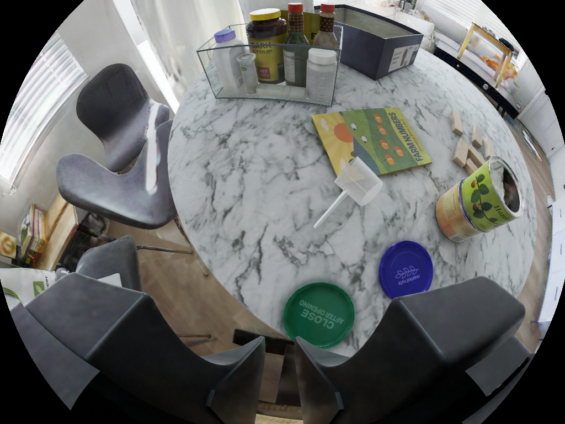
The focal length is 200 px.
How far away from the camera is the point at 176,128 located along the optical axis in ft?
1.138

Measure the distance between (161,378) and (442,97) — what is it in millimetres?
653

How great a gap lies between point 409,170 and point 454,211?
0.348ft

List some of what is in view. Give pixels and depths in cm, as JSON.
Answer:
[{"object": "can", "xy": [495, 203], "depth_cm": 13.4}, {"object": "blue lid", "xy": [411, 260], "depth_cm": 22.6}, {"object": "clear organizer tray", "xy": [268, 77], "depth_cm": 29.7}, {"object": "chair", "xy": [149, 184], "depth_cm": 67.9}, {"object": "dark purple-grey box", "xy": [387, 53], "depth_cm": 30.3}, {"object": "round green lid", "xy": [312, 303], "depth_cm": 21.9}]

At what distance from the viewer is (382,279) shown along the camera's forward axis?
0.719 ft

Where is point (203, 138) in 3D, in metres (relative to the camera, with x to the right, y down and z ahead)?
(-0.142, -0.132, 0.327)

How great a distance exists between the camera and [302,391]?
2.64 inches

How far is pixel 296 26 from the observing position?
0.740 feet

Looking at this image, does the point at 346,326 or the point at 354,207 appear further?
the point at 354,207

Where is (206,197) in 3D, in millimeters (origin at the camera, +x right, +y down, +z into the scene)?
(-114, -22, 283)

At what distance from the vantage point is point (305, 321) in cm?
21.2

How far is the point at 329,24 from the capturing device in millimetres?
228

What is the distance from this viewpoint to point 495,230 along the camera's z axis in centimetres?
22.6

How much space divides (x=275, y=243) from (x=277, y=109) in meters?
0.247

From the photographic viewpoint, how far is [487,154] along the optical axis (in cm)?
27.4

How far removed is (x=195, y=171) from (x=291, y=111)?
0.659ft

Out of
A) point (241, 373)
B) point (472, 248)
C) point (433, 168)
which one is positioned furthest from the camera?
point (433, 168)

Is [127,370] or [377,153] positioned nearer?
[127,370]
